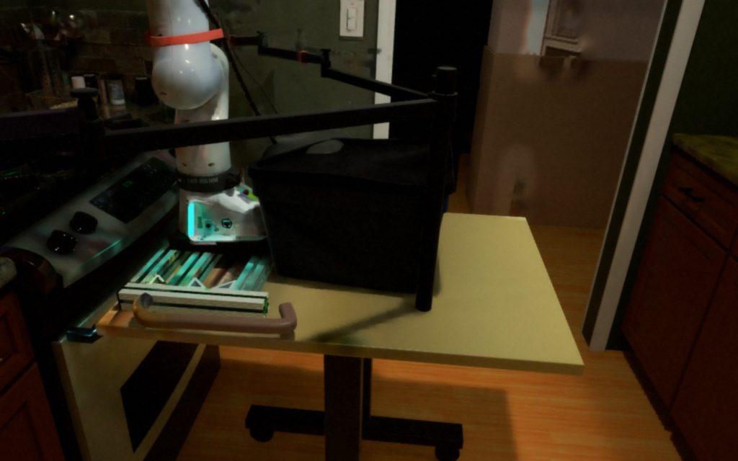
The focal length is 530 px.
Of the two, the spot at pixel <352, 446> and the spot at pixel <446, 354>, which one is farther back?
The spot at pixel <352, 446> is further away.

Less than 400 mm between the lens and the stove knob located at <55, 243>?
no

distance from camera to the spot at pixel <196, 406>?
It's about 1710 mm away.

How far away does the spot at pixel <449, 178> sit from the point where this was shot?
I'd say 995 mm.

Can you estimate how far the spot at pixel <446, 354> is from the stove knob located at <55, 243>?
About 711 mm apart.

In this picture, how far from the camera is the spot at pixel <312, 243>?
It's roughly 1061 mm from the lens.

